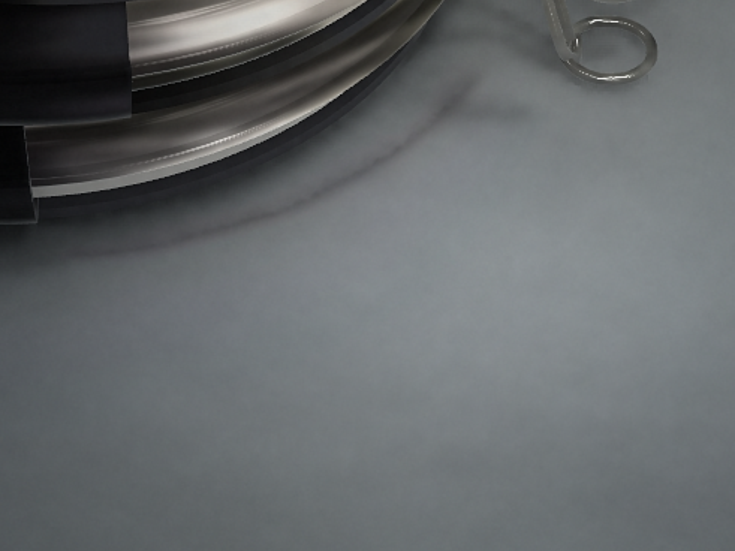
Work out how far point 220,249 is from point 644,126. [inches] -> 2.8
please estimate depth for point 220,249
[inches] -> 16.6
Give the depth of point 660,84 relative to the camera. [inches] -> 17.6
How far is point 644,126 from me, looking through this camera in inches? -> 17.3
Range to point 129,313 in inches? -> 16.3
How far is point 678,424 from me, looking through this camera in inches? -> 15.6
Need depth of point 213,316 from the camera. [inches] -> 16.2
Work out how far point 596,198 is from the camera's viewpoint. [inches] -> 16.9
